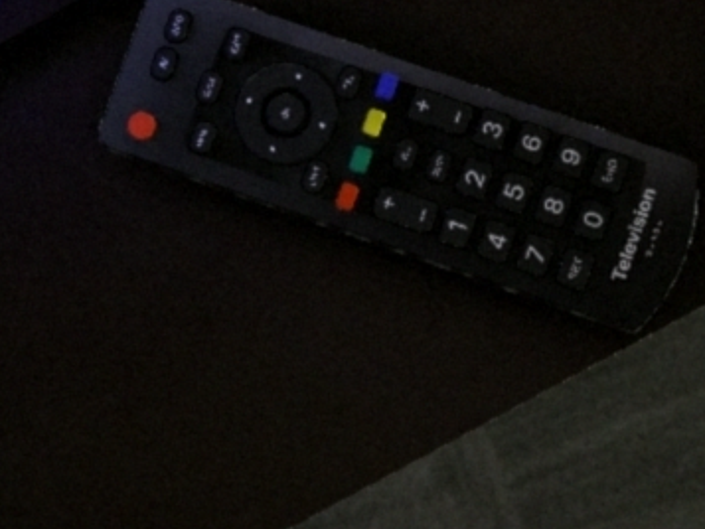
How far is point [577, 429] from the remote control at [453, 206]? 83.0 cm
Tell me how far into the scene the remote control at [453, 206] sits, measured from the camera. 46.7 cm
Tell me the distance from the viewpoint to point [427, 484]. 127.7 cm
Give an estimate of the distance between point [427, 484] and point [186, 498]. 80.2 cm
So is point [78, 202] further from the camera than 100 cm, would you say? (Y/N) N
